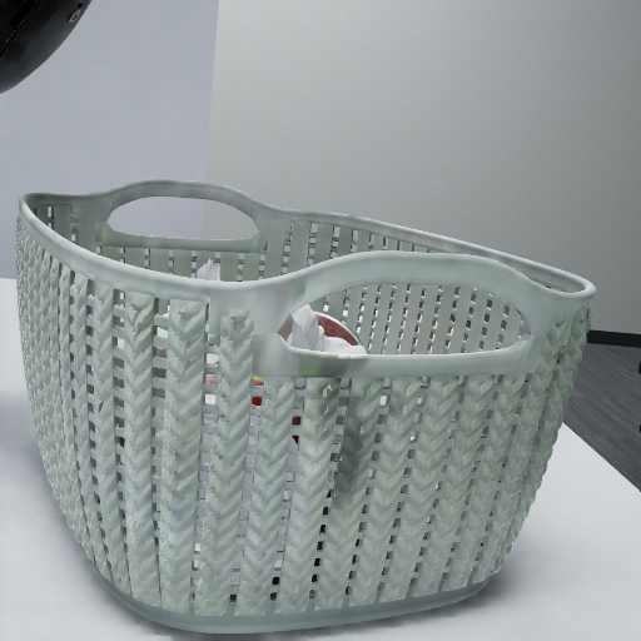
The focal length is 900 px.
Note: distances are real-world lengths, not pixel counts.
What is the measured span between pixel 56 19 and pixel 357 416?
17.0 centimetres

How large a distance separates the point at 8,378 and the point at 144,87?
315 mm

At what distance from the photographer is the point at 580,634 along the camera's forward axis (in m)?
0.252

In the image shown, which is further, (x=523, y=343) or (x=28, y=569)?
(x=28, y=569)

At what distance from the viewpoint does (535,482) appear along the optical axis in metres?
0.254

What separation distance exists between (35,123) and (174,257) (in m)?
0.330

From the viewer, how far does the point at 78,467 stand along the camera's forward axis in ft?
0.772

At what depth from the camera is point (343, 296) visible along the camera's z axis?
0.405 metres

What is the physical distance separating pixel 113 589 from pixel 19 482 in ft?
0.301

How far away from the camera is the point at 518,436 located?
241 mm

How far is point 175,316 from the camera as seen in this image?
19.6 cm

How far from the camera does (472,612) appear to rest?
0.844 ft

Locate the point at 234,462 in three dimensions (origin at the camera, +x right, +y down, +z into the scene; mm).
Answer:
(-20, 33, 209)

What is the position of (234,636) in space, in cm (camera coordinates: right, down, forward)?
(-2.2, 8.2, 23.2)

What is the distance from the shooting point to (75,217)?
14.77 inches

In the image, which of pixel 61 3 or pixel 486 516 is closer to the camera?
pixel 486 516

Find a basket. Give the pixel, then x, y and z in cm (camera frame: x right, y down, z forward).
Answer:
(71, 307), at (-6.2, -0.3, 22.3)
